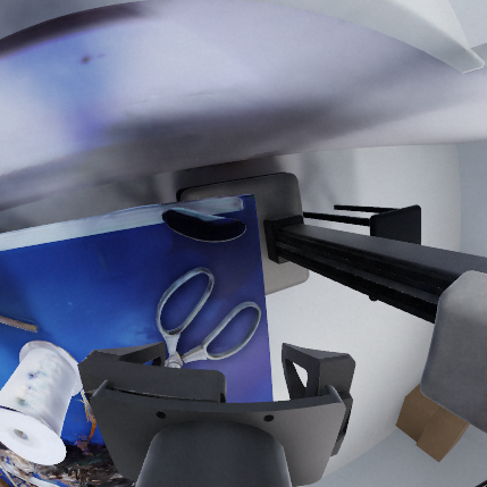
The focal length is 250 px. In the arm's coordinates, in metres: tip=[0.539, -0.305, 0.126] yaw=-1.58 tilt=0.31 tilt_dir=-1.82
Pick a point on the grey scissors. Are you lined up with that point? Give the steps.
Grey scissors: pixel (175, 334)
Spot straight below the gripper: (200, 304)
Error right in the image ≈ -0.030 m
Error up in the image ≈ -0.034 m
Image right, in the arm's axes = (cos(yaw), sin(yaw)) = (cos(-1.58), sin(-1.58)) = (-0.009, -1.000)
Image up, in the arm's axes = (-sin(yaw), cos(yaw)) = (1.000, -0.009)
Move = error right × image right + error up × image up = -0.030 × (-0.009, -1.000) + (-0.034) × (1.000, -0.009) = (-0.034, 0.030) m
Target = tip + move = (0.539, -0.305) + (-0.034, 0.030) = (0.505, -0.275) m
Distance to move = √((-0.034)² + 0.030²) = 0.045 m
Lined up (within 0.02 m)? 0.045 ≥ 0.02, so no
